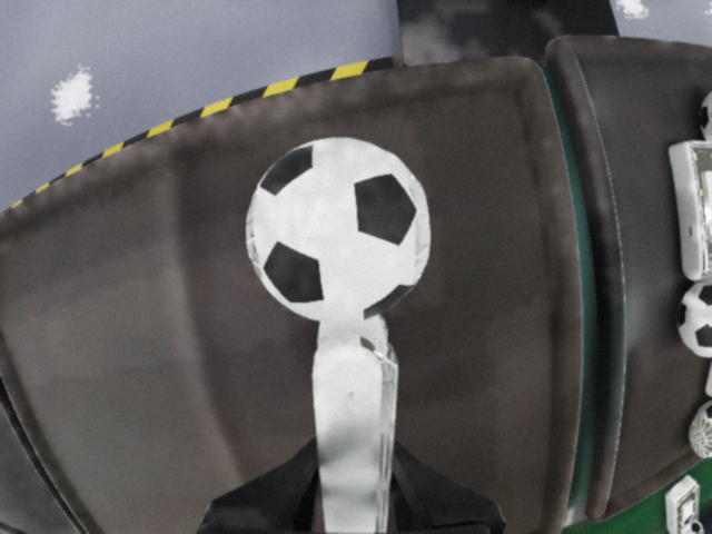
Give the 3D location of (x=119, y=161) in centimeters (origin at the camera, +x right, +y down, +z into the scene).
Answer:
(-16.2, -7.2, 20.1)

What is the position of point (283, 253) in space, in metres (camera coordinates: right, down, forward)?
(-0.020, -0.004, 0.097)

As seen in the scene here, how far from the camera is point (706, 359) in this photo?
22.4cm

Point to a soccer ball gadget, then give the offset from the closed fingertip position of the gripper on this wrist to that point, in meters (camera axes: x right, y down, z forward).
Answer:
(345, 246), offset (-0.002, -0.086, -0.051)

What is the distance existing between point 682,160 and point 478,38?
623 mm

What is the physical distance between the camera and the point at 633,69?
190 millimetres

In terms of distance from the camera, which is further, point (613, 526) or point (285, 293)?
point (613, 526)

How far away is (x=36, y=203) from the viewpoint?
0.676 ft

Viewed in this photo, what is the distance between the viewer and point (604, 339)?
8.63 inches

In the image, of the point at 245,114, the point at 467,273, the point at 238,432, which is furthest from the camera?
the point at 238,432

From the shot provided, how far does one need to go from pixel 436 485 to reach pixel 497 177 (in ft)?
0.60

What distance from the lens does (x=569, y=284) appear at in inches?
8.13

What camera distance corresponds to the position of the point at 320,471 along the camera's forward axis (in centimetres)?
12.6

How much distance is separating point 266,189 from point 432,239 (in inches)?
5.35

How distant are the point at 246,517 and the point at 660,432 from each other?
38.4cm

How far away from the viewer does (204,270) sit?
0.22 m

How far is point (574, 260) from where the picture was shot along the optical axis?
0.20m

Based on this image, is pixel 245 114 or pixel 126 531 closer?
pixel 245 114
